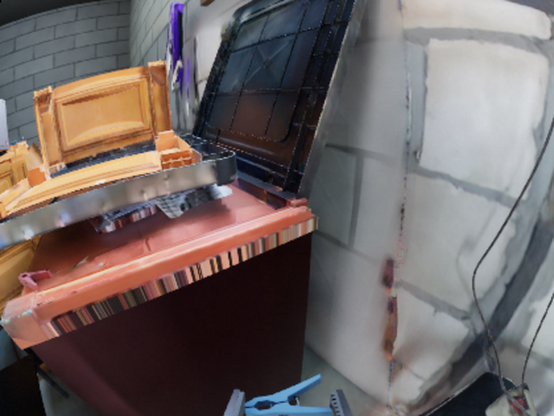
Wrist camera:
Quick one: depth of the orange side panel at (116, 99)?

0.531 metres

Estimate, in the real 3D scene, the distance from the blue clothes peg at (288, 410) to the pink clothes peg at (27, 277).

0.304 metres

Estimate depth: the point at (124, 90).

0.532 metres

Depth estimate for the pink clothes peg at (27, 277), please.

0.176 metres

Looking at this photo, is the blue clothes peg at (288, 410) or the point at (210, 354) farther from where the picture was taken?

the point at (210, 354)

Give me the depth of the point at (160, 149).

0.505 metres

